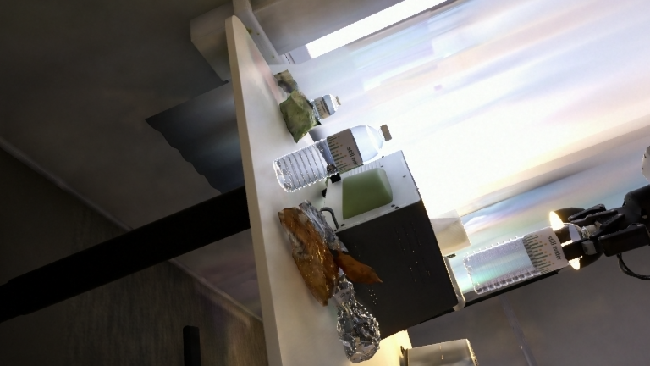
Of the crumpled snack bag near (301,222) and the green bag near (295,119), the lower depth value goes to the crumpled snack bag.
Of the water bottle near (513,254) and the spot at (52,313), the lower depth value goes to the water bottle near (513,254).
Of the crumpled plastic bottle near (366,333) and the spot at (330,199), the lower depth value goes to the crumpled plastic bottle near (366,333).
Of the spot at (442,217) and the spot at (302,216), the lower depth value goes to the spot at (302,216).
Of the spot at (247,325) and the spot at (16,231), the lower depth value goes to the spot at (16,231).
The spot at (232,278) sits 86.2 inches from the camera.
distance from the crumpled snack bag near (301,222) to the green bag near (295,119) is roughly 14.8 inches
